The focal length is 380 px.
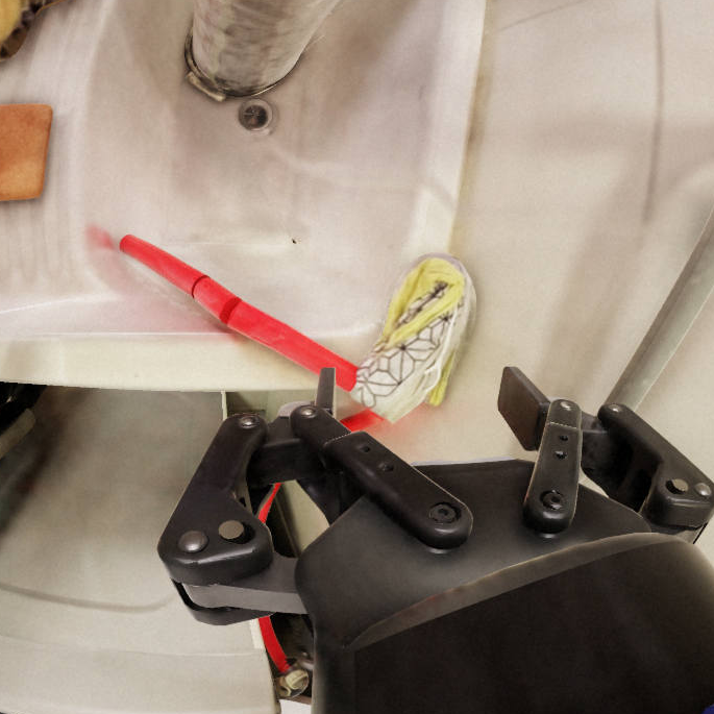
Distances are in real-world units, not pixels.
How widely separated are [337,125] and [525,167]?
0.25m

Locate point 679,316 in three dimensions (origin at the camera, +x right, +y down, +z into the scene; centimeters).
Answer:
(11.9, -1.4, 10.4)

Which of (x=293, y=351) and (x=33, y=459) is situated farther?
(x=33, y=459)

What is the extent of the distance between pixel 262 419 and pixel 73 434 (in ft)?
2.73

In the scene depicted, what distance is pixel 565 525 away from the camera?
2.60 inches

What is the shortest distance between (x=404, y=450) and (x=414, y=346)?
0.472ft

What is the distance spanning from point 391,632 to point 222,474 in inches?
2.39

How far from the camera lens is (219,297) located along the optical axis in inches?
9.44

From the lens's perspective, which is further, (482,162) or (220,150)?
(220,150)

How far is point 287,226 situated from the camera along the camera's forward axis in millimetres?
484

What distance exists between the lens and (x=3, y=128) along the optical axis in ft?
0.49

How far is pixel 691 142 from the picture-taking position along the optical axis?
0.10m

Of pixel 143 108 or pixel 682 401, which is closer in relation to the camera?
pixel 682 401

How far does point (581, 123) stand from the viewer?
0.533 ft

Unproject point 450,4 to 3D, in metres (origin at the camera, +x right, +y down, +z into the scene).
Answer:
(0.077, -0.287, 0.206)

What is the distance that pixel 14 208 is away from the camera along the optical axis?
7.33 inches

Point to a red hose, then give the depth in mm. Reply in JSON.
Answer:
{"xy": [269, 333], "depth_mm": 242}

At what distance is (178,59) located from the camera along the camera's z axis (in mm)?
334
